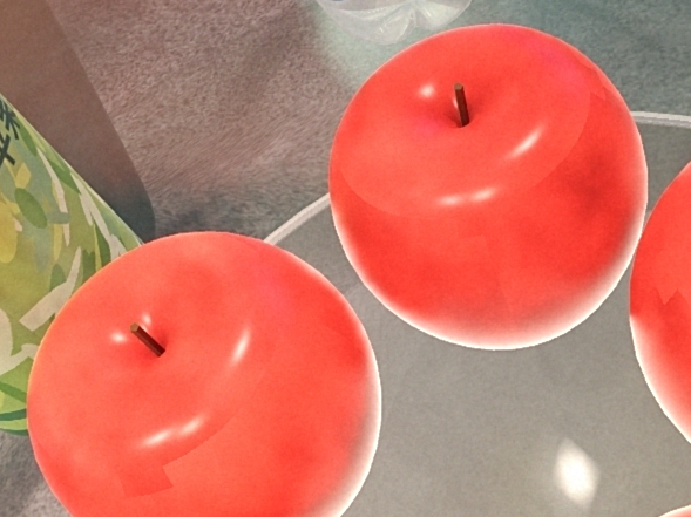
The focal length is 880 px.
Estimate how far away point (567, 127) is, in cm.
16.5
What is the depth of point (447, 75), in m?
0.180
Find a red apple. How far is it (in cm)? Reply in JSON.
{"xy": [546, 169], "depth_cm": 16.2}
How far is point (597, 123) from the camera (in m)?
0.169
